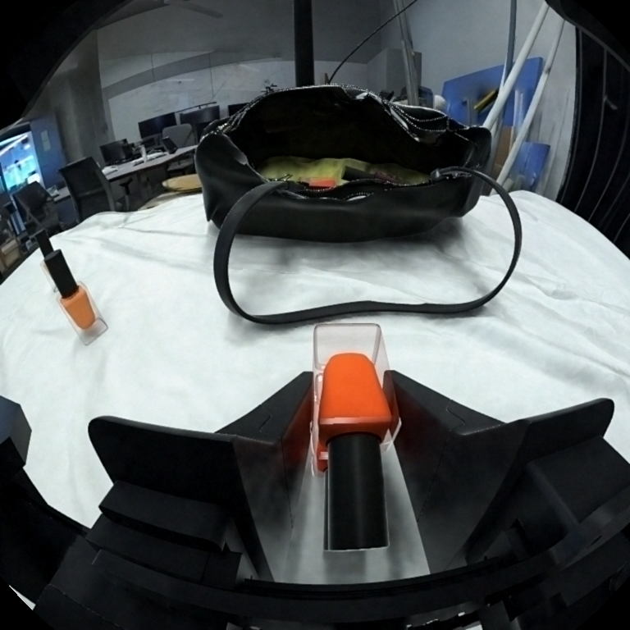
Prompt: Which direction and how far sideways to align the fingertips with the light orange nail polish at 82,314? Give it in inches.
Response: I'd say 7.7 in to the left.

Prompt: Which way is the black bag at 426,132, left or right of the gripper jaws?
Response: My answer: right.

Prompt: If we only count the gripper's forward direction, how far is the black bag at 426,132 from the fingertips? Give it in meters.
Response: Estimated 0.186 m.

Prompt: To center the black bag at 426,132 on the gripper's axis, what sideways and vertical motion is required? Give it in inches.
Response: You'd move 3.9 in to the right and 6.8 in up.

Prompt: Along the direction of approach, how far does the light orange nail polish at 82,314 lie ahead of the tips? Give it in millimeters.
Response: 61 mm.

